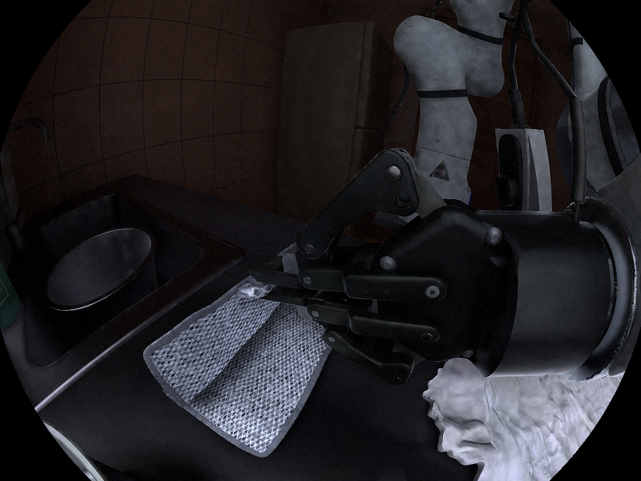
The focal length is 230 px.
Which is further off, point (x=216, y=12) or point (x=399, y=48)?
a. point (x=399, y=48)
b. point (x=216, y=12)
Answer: b
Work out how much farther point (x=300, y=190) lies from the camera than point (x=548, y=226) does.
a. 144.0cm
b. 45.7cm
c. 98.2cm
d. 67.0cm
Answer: a
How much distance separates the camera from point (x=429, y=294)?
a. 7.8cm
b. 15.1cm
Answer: a
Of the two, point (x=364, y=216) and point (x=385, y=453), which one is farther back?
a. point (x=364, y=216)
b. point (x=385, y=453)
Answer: a
